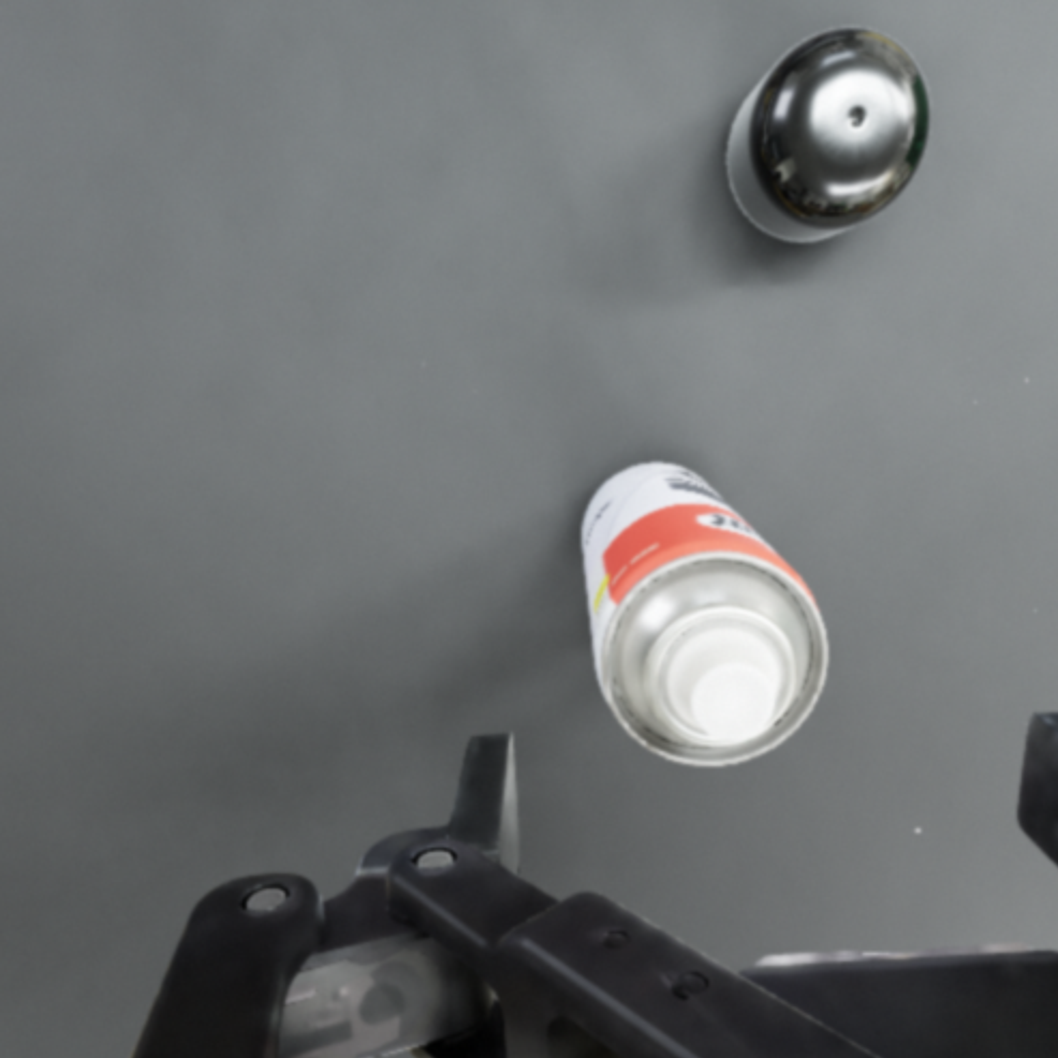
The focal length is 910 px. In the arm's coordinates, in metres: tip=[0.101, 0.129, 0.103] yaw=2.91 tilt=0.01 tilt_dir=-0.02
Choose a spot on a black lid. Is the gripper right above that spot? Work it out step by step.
Black lid: pixel (861, 147)
Going straight down, the gripper lands at: (735, 711)
Error right in the picture ≈ 0.053 m
Error up in the picture ≈ 0.117 m
Picture right, in the arm's axes = (cos(yaw), sin(yaw)) = (cos(2.91), sin(2.91)) = (-0.973, 0.230)
Picture up, in the arm's axes = (-sin(yaw), cos(yaw)) = (-0.230, -0.973)
Move = error right × picture right + error up × picture up = 0.053 × (-0.973, 0.230) + 0.117 × (-0.230, -0.973) = (-0.078, -0.102) m
Target = tip + move = (0.101, 0.129) + (-0.078, -0.102) = (0.023, 0.027) m
Distance to move = √((-0.078)² + (-0.102)²) = 0.128 m
Lined up (within 0.02 m)? 0.128 ≥ 0.02, so no
